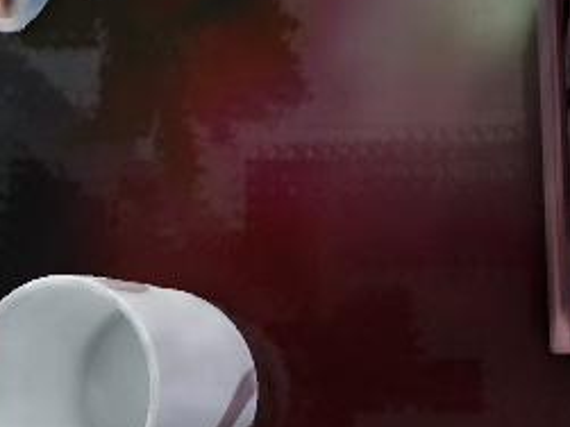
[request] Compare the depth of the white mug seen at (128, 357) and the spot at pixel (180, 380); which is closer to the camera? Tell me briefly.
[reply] The spot at pixel (180, 380).
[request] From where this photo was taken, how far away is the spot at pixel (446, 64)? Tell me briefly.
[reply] Approximately 272 millimeters.
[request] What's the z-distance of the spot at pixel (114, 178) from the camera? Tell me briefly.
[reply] About 299 millimeters.
